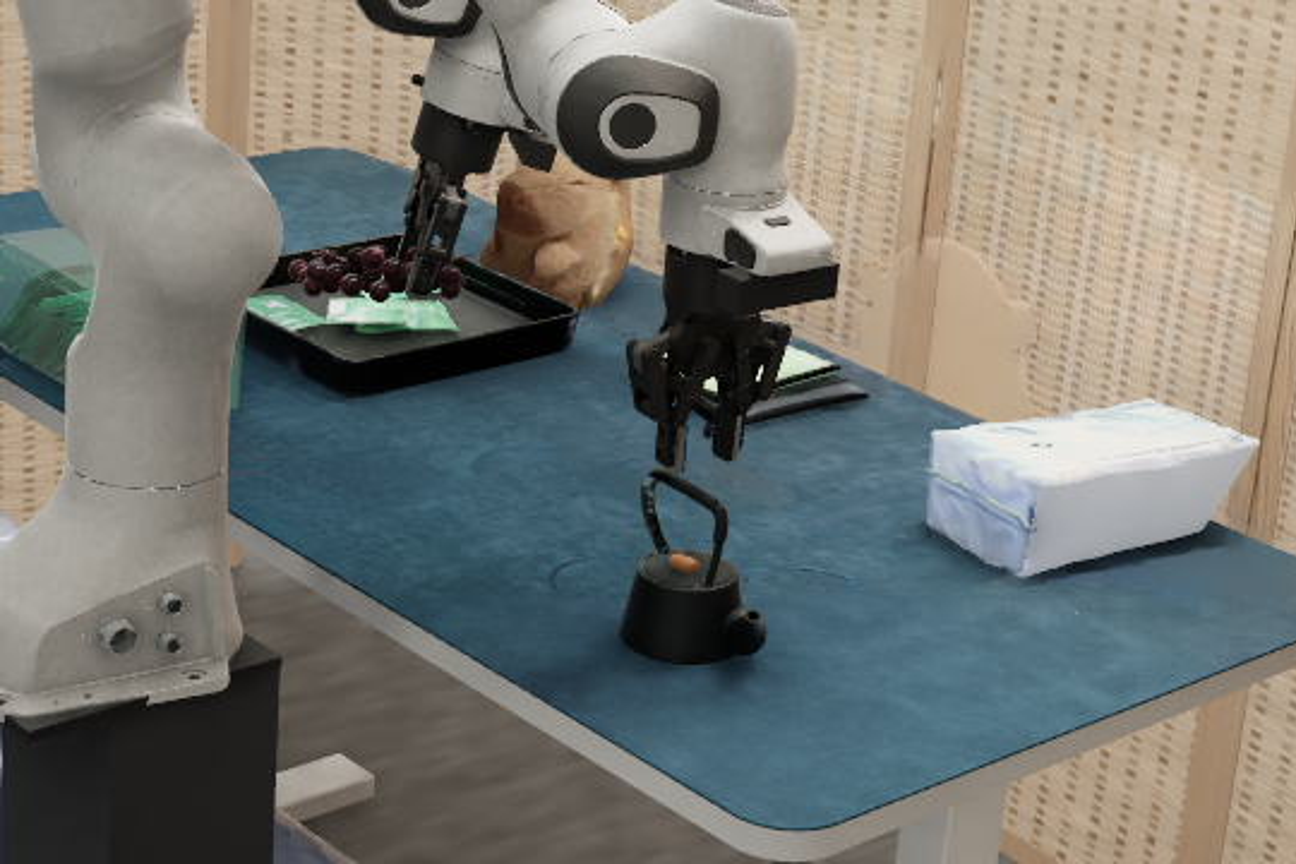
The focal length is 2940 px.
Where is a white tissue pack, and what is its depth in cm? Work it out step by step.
Location: (1016, 478)
Edge pixels: (926, 512), (1245, 464)
Size in pixels = √((1245 - 926)² + (512 - 464)²) = 323 px
Actual size ≈ 27.1 cm
Depth = focal length · actual size / size in pixels = 2940 · 27.1 / 323 = 246.7 cm
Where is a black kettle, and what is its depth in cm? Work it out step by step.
Location: (697, 632)
Edge pixels: (687, 664), (714, 496)
Size in pixels = √((714 - 687)² + (664 - 496)²) = 170 px
Actual size ≈ 12.4 cm
Depth = focal length · actual size / size in pixels = 2940 · 12.4 / 170 = 214.4 cm
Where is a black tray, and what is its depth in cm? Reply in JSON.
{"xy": [334, 358], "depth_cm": 255.4}
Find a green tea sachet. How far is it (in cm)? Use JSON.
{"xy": [433, 320], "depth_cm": 274.4}
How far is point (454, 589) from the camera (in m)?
2.22
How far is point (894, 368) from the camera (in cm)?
332.0
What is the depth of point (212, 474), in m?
2.02
